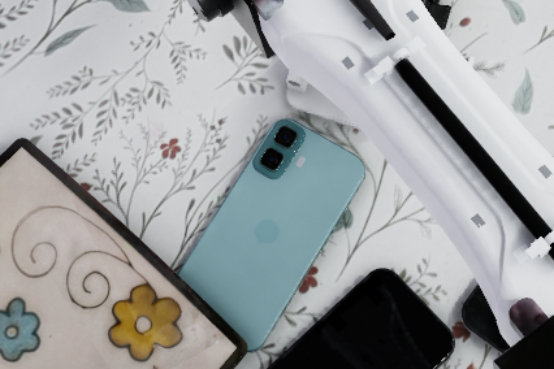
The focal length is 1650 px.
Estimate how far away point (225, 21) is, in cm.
114.2
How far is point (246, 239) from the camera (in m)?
1.071
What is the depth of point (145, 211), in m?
1.096
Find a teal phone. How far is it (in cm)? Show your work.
Location: (290, 230)
Edges: (221, 204), (314, 261)
Apparent size = √((314 − 221)² + (261 − 204)²) = 109 px
Actual size ≈ 7.2 cm
Depth = focal length × actual size / apparent size = 1650 × 7.2 / 109 = 109.0 cm
